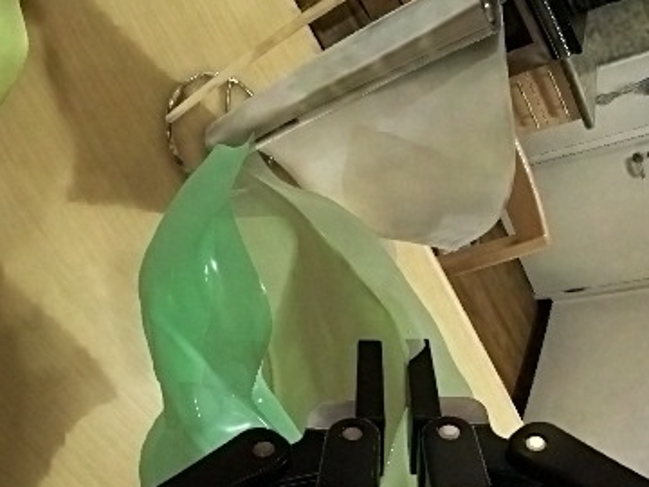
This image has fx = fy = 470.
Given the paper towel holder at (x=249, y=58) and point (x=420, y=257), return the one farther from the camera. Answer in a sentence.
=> Point (x=420, y=257) is farther.
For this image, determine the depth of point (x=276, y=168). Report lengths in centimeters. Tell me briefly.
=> About 48.3cm.
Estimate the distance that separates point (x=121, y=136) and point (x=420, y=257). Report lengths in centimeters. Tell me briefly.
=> approx 42.8cm
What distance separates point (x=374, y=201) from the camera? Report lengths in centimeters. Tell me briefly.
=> Depth: 39.5cm.
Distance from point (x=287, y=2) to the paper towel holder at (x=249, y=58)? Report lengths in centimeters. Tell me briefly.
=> Roughly 28.0cm.
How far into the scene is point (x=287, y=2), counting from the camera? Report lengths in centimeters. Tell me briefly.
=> Depth: 52.5cm.
